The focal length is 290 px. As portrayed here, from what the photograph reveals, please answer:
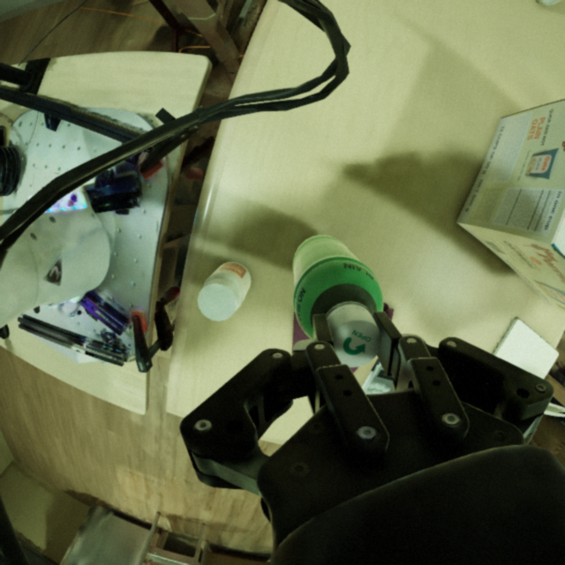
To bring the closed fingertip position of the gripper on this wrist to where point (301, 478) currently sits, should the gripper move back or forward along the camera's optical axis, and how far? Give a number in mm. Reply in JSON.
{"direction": "back", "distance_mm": 107}

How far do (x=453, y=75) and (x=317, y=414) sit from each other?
46.7cm

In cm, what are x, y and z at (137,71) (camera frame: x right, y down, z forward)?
(-23.5, -34.0, 33.6)

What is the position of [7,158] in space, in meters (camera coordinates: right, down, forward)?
(-0.513, -0.231, 0.325)

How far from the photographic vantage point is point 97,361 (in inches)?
19.35

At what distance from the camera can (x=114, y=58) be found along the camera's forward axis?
1.070 feet

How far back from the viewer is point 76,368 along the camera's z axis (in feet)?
1.648

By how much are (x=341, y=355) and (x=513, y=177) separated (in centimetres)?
31.4

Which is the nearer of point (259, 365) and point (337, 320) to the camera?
point (259, 365)

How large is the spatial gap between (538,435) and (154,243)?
2113 millimetres

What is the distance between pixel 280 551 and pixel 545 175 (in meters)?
0.358

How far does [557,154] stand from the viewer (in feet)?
0.593

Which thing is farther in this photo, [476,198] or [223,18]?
[223,18]

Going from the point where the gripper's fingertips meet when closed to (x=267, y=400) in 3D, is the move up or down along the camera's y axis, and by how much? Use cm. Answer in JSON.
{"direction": "down", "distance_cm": 2.5}

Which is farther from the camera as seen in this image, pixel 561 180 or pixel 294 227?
pixel 294 227

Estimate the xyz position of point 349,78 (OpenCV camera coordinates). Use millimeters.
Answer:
(88, -270, 307)

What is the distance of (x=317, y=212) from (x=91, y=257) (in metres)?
0.320

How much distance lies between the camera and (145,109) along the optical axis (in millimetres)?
357

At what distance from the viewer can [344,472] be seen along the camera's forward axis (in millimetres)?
61

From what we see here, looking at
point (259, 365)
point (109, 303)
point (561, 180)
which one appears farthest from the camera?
point (109, 303)

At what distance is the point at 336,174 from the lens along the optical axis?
347mm

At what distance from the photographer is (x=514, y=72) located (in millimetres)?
274

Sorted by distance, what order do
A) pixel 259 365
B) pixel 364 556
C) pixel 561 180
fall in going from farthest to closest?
pixel 561 180, pixel 259 365, pixel 364 556

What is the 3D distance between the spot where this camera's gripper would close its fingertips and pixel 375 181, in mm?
254

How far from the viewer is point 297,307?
198 mm

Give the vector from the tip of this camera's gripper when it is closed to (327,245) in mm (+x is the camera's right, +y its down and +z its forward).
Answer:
(1, -60, 87)

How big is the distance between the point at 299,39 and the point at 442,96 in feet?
0.703
